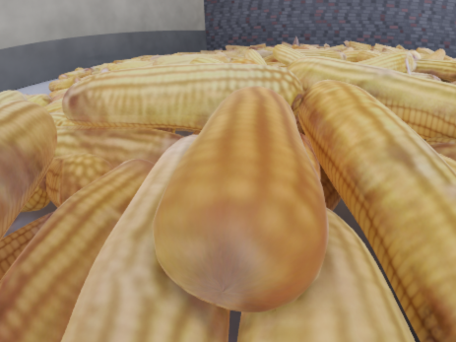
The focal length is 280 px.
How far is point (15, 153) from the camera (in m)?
0.07
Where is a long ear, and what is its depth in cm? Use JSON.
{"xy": [419, 238], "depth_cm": 7.4}
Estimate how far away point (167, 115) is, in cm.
17.7
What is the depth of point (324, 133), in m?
0.14
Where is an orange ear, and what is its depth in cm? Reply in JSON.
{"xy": [264, 196], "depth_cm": 5.3}
